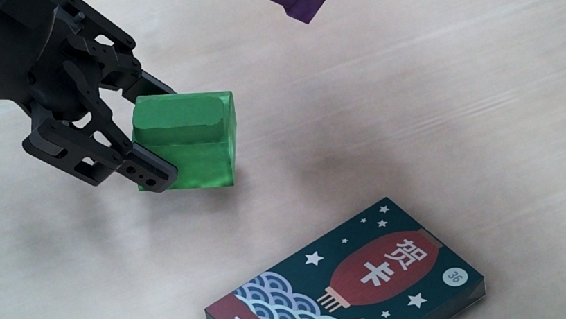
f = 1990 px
Question: From the camera, how far is the green block located at (x=199, y=137)?
A. 0.28 m B. 1.26 m C. 0.60 m D. 0.14 m
Answer: B

Question: Pixel (x=429, y=68) — depth?
A. 2.77 m B. 1.40 m
Answer: B

Question: What's the camera's distance to pixel (x=143, y=272)?
A. 0.47 m B. 0.78 m C. 1.28 m D. 2.10 m
Answer: C

Question: What is the depth value of pixel (x=53, y=165)?
A. 1.23 m B. 0.14 m C. 0.59 m D. 0.29 m
Answer: A

Question: What's the range from the camera to pixel (x=479, y=133)?
A. 1.35 m B. 0.67 m
Answer: A

